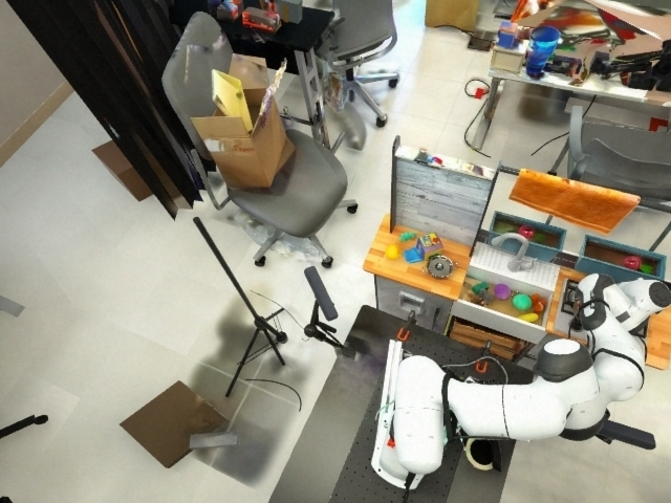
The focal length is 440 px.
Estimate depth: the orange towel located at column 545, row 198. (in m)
1.4 m, roughly.
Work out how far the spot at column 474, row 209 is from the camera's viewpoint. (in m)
It's 1.6 m away.
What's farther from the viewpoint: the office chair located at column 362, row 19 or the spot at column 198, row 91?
The office chair located at column 362, row 19 is deeper.
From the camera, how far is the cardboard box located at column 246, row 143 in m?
I'd say 1.9 m.
